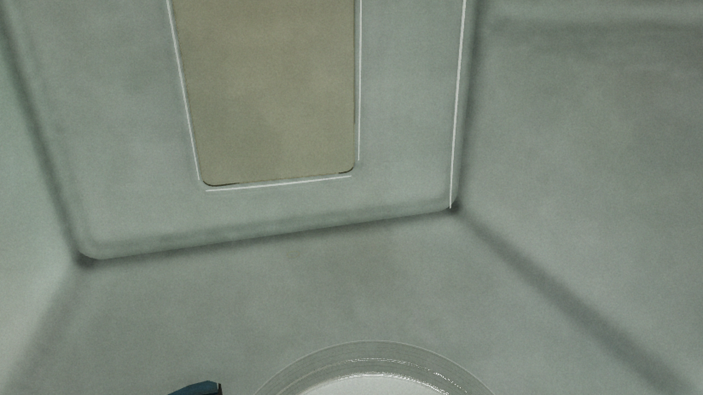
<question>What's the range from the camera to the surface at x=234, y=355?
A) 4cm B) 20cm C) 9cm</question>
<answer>B</answer>
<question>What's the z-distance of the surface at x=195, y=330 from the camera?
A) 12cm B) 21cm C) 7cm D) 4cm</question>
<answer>B</answer>
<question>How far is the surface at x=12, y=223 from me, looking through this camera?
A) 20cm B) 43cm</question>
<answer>A</answer>
